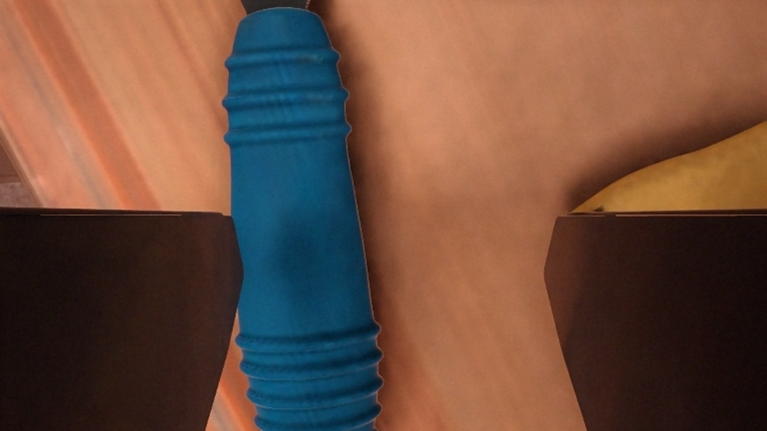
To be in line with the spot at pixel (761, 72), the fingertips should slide 0.067 metres right.
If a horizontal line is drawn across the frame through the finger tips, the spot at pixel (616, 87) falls above it.
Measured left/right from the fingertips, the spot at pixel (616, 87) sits 0.041 metres right.
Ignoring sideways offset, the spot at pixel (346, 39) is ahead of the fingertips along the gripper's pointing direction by 0.043 metres.
